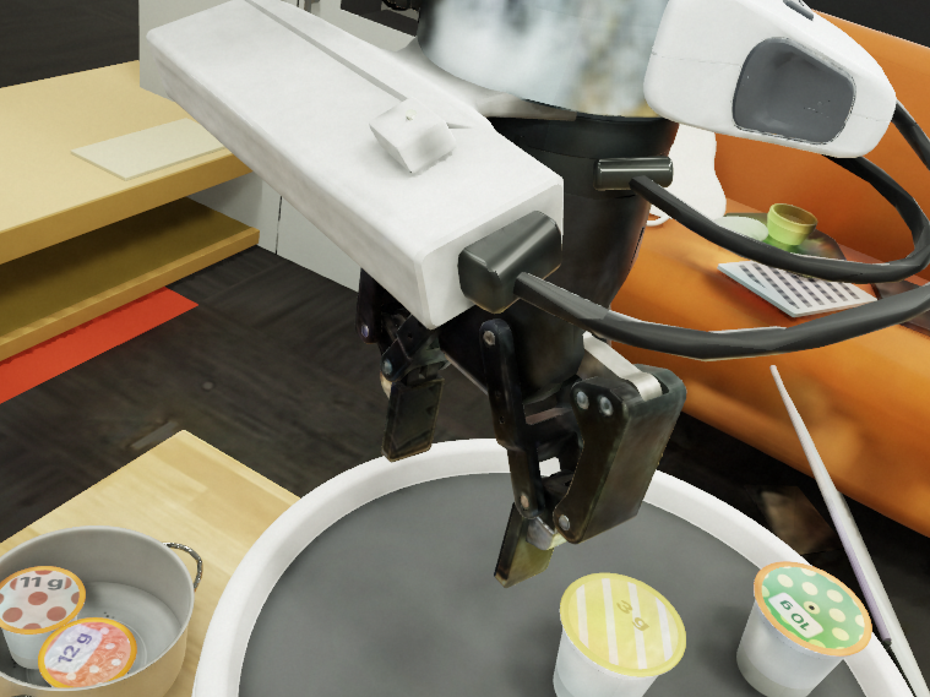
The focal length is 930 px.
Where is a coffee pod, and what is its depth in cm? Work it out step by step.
Position in the image: (610, 614)
Opposite edges: (556, 694), (655, 590)
Apparent span = sqrt((655 - 556)^2 + (694 - 590)^2) = 144 px
Physical span ≈ 5.9 cm
Depth = focal length * physical span / apparent span = 930 * 5.9 / 144 = 38.1 cm
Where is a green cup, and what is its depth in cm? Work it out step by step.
Position in the image: (782, 229)
Opposite edges: (768, 213), (811, 235)
Apparent span = sqrt((811 - 768)^2 + (235 - 213)^2) = 48 px
Physical span ≈ 10.0 cm
Depth = focal length * physical span / apparent span = 930 * 10.0 / 48 = 193.8 cm
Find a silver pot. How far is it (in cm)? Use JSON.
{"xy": [134, 598], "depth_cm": 60.7}
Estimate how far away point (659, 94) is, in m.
0.23
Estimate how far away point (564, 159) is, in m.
0.25
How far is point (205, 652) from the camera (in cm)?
35.3
